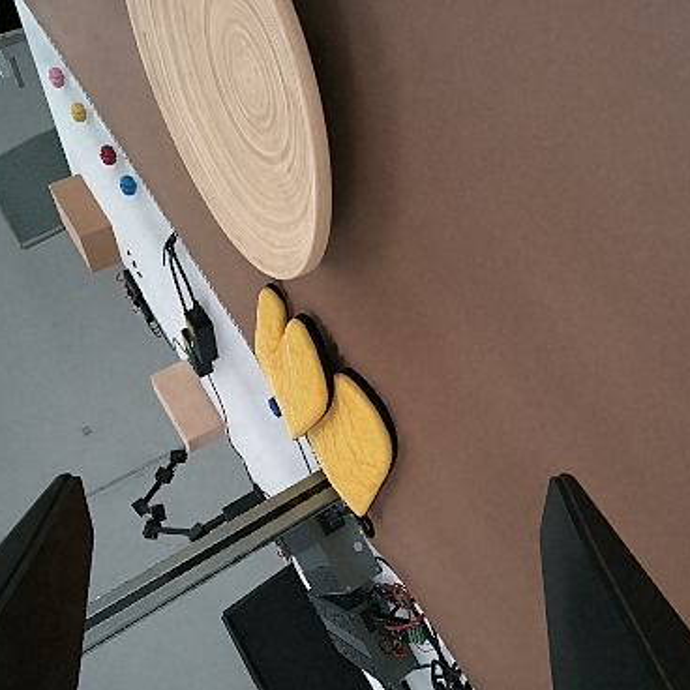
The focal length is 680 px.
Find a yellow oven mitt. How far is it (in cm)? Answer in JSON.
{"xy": [302, 344], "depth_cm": 64.7}
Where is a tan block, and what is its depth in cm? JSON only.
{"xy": [188, 417], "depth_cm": 146.9}
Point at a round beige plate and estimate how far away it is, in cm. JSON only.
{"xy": [261, 171], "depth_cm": 56.0}
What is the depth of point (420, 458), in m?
0.593
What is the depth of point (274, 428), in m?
1.085
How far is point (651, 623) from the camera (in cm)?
7.0
